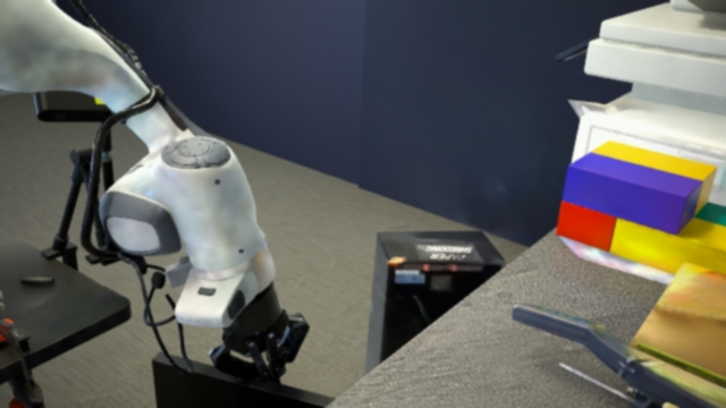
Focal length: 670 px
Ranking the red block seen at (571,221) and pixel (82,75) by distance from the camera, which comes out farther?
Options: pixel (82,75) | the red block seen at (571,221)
the red block seen at (571,221)

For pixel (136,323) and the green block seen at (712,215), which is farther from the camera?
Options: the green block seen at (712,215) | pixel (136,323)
pixel (136,323)

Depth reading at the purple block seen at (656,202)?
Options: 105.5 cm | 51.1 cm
105.5 cm

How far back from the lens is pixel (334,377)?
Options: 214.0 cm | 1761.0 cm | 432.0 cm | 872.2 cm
214.0 cm

